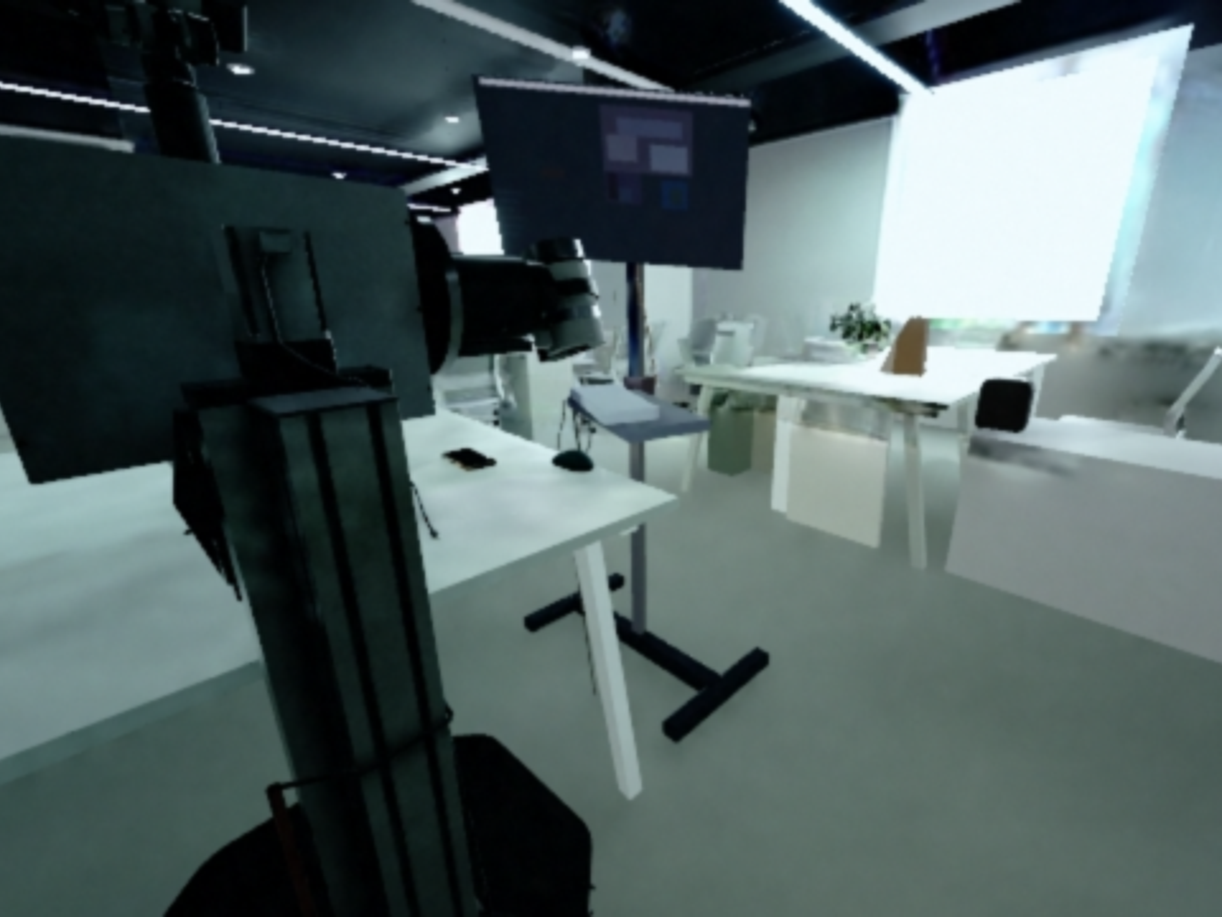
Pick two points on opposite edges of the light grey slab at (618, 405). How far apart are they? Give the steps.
Physical size ≈ 16.4 cm
Endpoints: (581, 405), (651, 405)
Size in the image = 651 - 581 = 70 px
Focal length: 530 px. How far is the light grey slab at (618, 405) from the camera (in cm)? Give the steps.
Distance from the camera = focal length × physical size / size in the image = 530 × 16.4 / 70 = 124.2 cm
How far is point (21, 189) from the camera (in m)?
0.384
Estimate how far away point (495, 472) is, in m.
1.177
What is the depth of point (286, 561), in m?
0.443
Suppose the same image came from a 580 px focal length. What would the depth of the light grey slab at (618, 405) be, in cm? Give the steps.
Distance from the camera = focal length × physical size / size in the image = 580 × 16.4 / 70 = 135.9 cm
